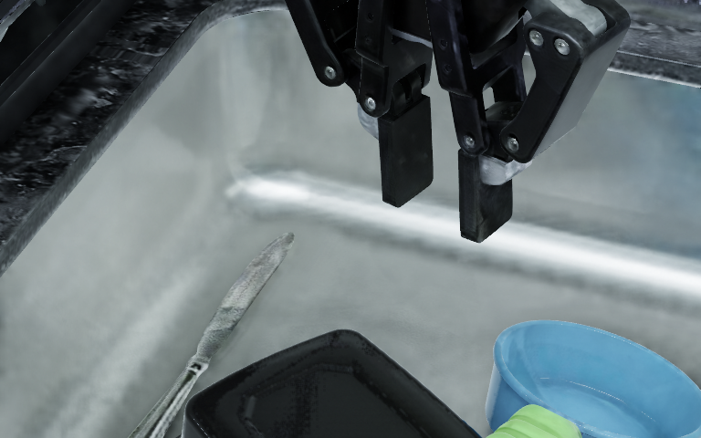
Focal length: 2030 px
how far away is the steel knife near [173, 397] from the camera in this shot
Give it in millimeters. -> 1078 mm
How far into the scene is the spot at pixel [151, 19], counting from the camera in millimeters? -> 1110 mm
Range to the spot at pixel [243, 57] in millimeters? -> 1154 mm
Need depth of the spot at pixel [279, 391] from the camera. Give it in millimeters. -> 1017 mm
